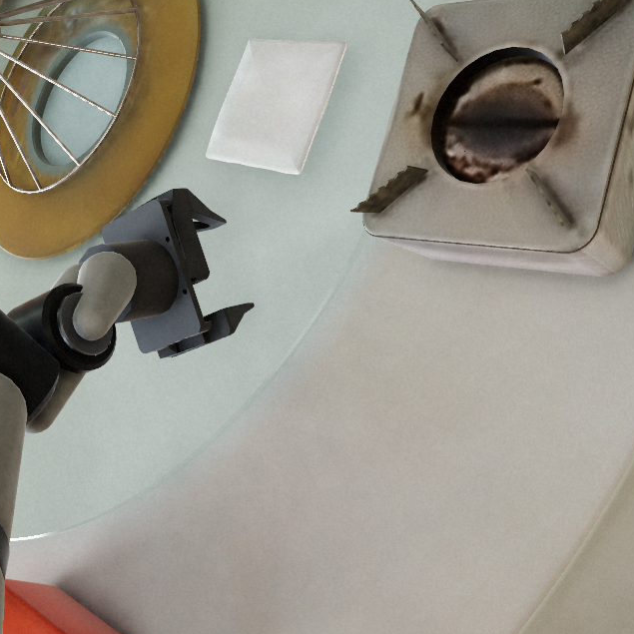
1. Under 100 centimetres from the camera, the surface at (x=142, y=525)?
Yes
2. The grey stove at (x=507, y=85) — depth? Use centimetres. Say it as you would aloud.
Sixty-one centimetres
3. the depth at the surface at (x=430, y=531)? Use centimetres. Say it as you would aloud.
Sixty-two centimetres
4. Depth estimate for the surface at (x=394, y=402), please. Use centimetres. Say it as you would aloud.
Sixty-seven centimetres
5. Am I right that the surface at (x=530, y=437) is closer to the camera than the surface at (x=18, y=409), or not?
No
6. distance from camera to the surface at (x=186, y=350)? Use centimetres. Say it as you would aloud.
Seventy-one centimetres
7. How far away does the surface at (x=631, y=98) sit from the point where this was shot? Use centimetres. Say it as you would aloud.
Fifty-four centimetres
